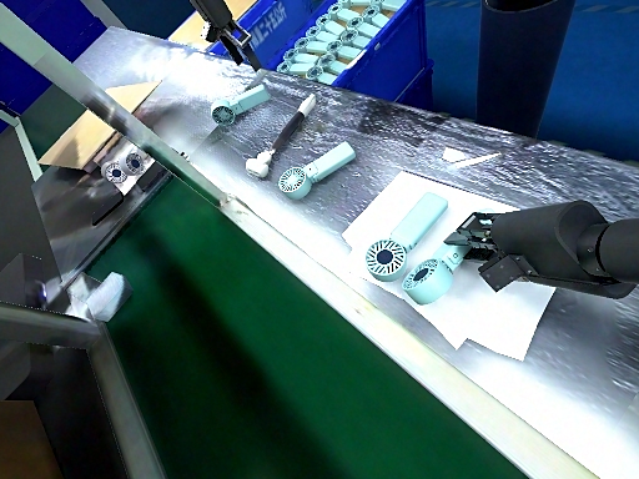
what's the real distance the packed fan at [335, 45] to the tan sheet at [87, 137]
Round it. Reply in plain English. ~97cm
what's the real distance pixel [589, 23] to pixel [247, 243]
Round it. Reply in plain English. ~197cm
what's the real distance pixel [508, 170] to pixel [206, 89]
Round it. Reply in plain English. ~101cm
what's the real distance pixel [154, 318] to pixel [438, 99]
Round it. Reply in plain English. ~166cm
